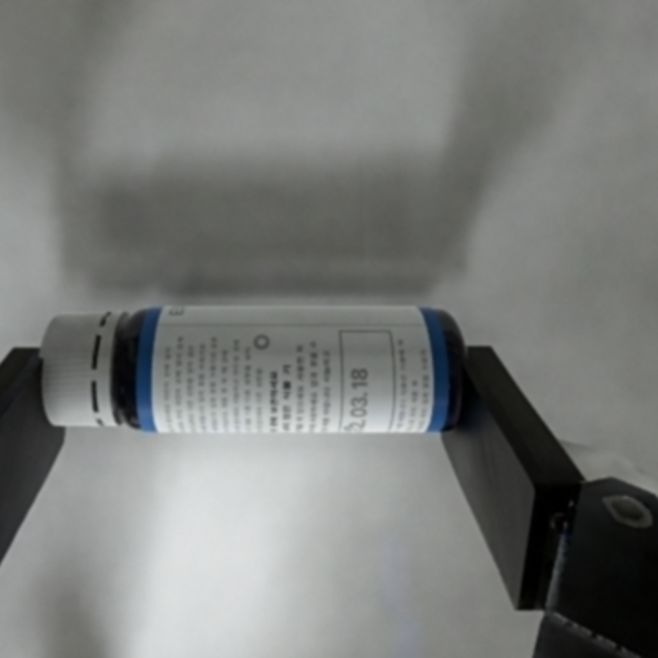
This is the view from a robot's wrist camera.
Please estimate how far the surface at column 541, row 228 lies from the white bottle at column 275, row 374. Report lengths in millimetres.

approximately 69 millimetres

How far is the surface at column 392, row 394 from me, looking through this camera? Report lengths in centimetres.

approximately 11 centimetres

